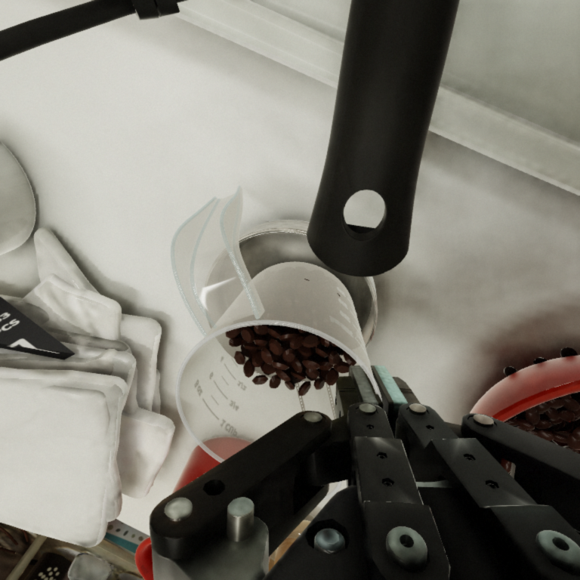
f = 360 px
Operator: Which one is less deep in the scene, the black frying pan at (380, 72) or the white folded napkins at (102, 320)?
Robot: black frying pan
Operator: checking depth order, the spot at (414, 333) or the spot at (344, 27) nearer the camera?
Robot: spot at (344, 27)
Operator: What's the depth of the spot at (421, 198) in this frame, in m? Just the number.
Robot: 0.183
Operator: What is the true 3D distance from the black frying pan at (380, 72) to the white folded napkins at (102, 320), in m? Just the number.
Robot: 0.206
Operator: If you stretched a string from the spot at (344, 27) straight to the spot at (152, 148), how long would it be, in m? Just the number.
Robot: 0.111
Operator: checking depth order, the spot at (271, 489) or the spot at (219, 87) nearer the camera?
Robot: spot at (271, 489)
